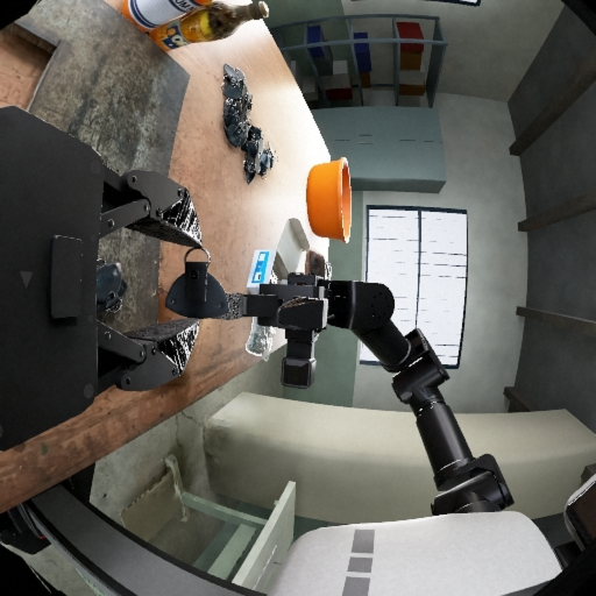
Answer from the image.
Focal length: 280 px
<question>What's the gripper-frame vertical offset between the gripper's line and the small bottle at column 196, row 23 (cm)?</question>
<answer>Up by 34.0 cm.</answer>
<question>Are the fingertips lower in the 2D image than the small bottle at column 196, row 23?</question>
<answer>Yes.</answer>
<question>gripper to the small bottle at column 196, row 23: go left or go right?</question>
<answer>Left.</answer>
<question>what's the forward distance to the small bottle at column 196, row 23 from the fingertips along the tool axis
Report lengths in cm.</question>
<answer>Roughly 3.2 cm.</answer>
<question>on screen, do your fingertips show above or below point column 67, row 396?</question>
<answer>Above.</answer>
